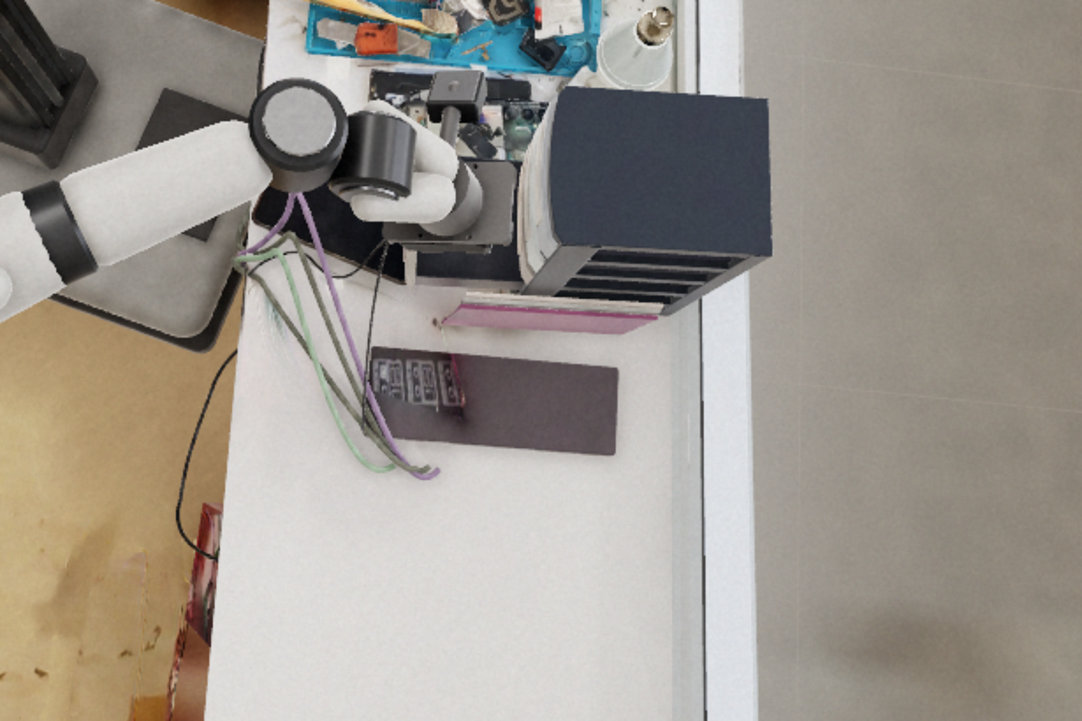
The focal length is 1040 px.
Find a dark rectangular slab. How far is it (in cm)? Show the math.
Location: (570, 421)
Edges: (488, 446), (496, 356)
Size in pixels = √((496 − 488)² + (446 − 356)²) = 90 px
True size ≈ 8.5 cm
Distance from the camera = focal length × true size ÷ size in pixels = 1040 × 8.5 ÷ 90 = 98.2 cm
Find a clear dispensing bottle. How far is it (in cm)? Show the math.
Location: (643, 69)
Edges: (596, 54), (671, 54)
Size in pixels = 671 − 596 = 75 px
True size ≈ 7.7 cm
Distance from the camera = focal length × true size ÷ size in pixels = 1040 × 7.7 ÷ 75 = 106.8 cm
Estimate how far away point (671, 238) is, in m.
0.79
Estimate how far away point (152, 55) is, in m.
1.57
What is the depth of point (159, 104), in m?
1.55
